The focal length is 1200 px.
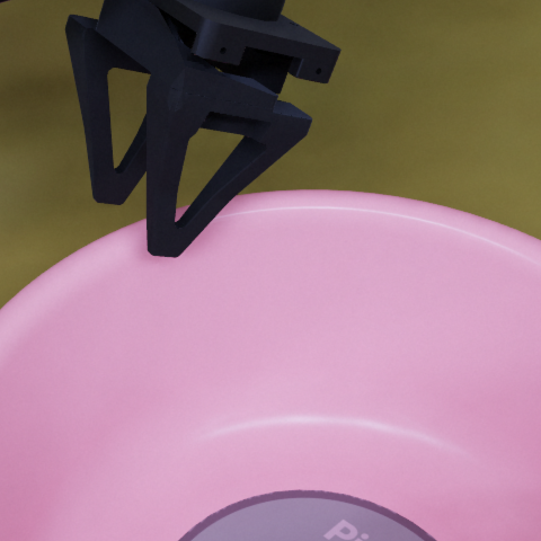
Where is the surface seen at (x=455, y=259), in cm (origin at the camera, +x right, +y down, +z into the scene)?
(8.1, -0.4, 53.2)

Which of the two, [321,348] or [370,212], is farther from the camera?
[321,348]

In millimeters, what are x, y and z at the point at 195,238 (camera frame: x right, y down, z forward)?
(-31, -13, 494)

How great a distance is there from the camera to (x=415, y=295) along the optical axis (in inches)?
21.59

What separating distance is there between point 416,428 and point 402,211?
116 mm

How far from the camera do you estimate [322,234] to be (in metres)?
0.534

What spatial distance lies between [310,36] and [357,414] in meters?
0.200

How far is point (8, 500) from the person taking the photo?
47.9 cm

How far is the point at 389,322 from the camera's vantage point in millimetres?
560

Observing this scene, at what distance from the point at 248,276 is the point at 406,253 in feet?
0.231

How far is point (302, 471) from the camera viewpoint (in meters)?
0.574

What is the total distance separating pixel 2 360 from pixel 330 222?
158 millimetres

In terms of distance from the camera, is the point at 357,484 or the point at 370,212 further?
the point at 357,484

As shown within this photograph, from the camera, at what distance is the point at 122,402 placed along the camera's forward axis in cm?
54.2

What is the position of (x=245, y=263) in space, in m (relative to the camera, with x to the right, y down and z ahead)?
(-0.011, -0.003, 0.536)

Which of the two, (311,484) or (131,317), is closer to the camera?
(131,317)

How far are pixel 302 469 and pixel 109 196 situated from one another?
0.162 meters

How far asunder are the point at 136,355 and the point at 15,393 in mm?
75

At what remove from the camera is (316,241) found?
53.6cm

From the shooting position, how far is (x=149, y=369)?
544mm

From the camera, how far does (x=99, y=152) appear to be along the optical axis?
1.690 ft
